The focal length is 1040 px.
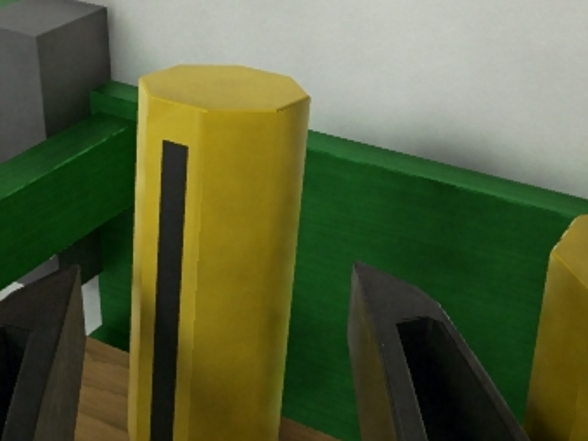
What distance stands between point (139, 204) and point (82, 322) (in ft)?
0.044

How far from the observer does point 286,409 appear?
0.724 ft

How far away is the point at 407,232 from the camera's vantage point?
18.6cm

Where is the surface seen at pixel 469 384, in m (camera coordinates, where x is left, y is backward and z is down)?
(-0.014, -0.086, 0.013)

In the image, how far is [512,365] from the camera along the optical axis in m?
0.187

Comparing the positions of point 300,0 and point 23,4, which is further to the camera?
point 23,4

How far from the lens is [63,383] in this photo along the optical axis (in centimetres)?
8.9

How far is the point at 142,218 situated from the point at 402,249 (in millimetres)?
92

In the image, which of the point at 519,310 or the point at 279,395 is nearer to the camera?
the point at 279,395

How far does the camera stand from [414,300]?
0.310 ft

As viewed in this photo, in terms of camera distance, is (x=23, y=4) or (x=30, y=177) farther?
(x=23, y=4)

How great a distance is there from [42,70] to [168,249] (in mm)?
106

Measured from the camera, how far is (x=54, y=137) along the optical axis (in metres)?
0.200

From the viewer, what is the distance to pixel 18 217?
0.601 feet

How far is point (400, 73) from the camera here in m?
0.183

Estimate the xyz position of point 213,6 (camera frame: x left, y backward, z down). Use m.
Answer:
(0.015, -0.196, -0.041)

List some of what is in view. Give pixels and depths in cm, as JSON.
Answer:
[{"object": "yellow peg", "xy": [239, 251], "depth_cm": 10.1}]

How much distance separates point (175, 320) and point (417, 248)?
0.089 metres
